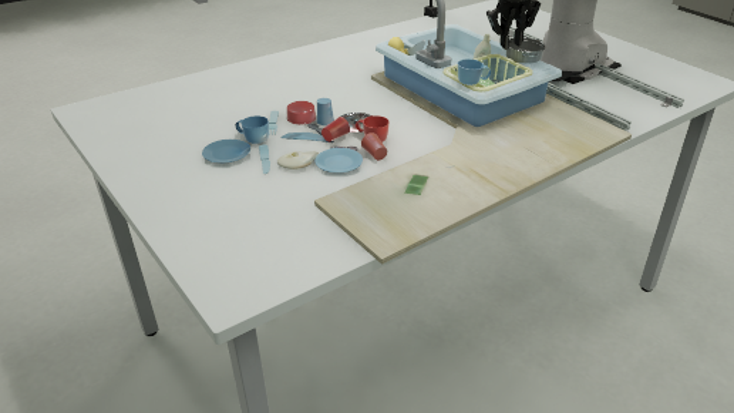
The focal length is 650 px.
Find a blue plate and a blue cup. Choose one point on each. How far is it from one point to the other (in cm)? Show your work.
Blue plate: pixel (353, 158), depth ~ 136.6 cm
Blue cup: pixel (467, 71), depth ~ 140.4 cm
Difference in the image plane ~ 31.1 cm
Depth difference = 140.4 - 136.6 = 3.8 cm
Distance = sqrt(difference in the image plane**2 + depth difference**2) = sqrt(31.1**2 + 3.8**2) = 31.3 cm
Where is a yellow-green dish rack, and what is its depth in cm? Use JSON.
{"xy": [450, 71], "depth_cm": 150.7}
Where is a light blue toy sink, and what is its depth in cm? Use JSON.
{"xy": [417, 79], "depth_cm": 157.1}
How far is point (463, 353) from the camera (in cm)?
191.7
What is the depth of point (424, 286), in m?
2.150
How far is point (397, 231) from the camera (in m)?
1.153
